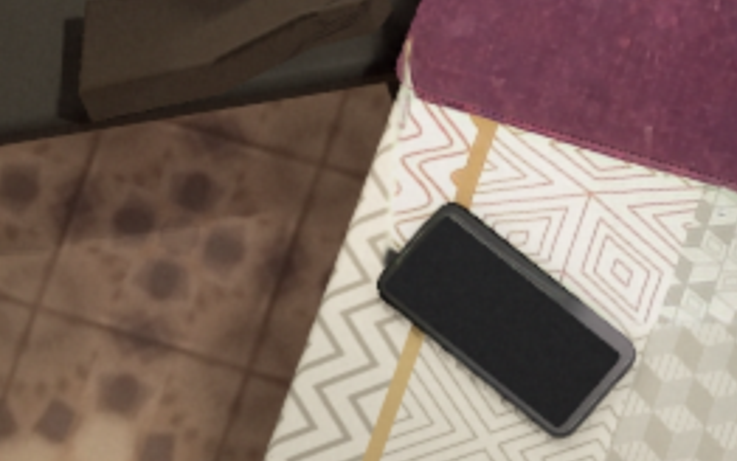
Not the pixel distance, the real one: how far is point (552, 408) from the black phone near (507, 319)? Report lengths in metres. 0.07 meters
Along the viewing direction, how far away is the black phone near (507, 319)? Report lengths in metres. 4.47 meters
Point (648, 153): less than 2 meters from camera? No
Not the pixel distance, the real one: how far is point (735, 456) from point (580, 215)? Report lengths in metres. 0.19 meters
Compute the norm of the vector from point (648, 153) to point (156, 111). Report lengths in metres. 0.52 meters
